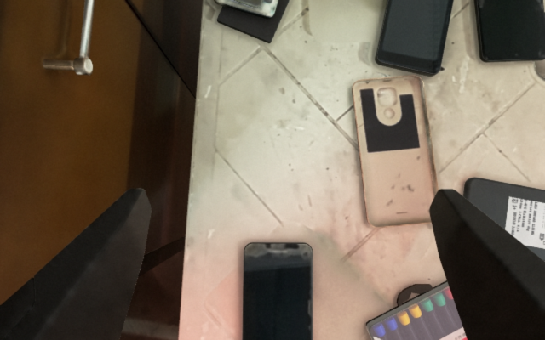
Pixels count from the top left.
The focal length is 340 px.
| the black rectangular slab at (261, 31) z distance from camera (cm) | 37.6 |
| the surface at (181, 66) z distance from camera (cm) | 64.0 |
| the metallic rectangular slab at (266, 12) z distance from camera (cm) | 37.0 |
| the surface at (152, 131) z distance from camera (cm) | 49.8 |
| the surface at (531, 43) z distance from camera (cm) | 37.8 |
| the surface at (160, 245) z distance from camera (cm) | 56.2 |
